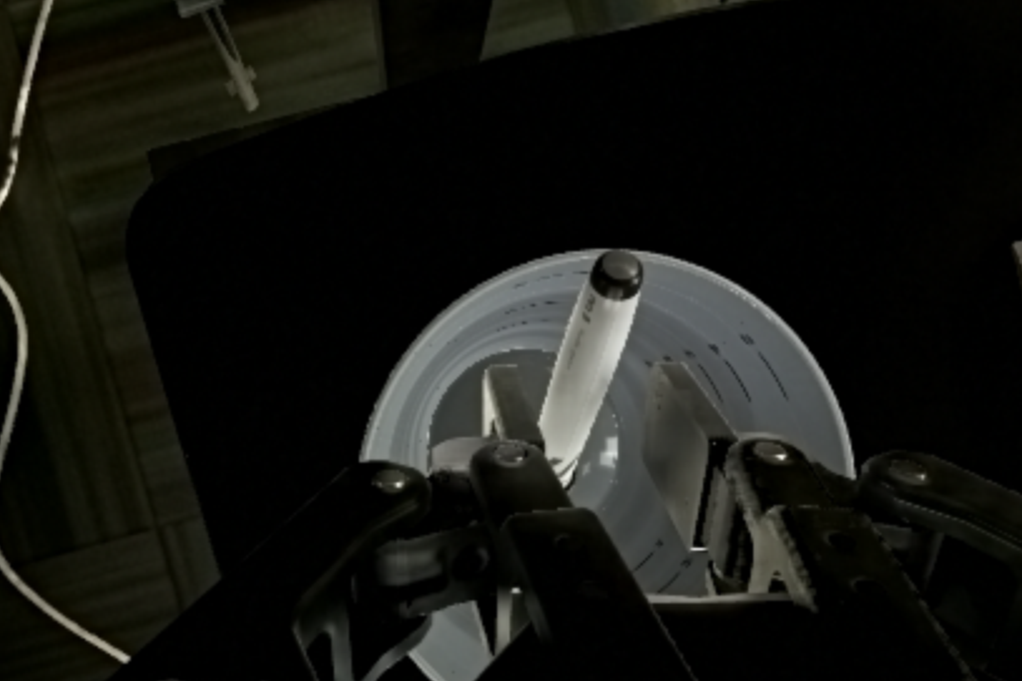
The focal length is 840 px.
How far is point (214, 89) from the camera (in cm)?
94.3
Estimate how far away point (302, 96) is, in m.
0.94
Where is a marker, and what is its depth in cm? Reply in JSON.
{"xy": [613, 275], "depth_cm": 14.1}
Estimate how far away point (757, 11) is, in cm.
26.3
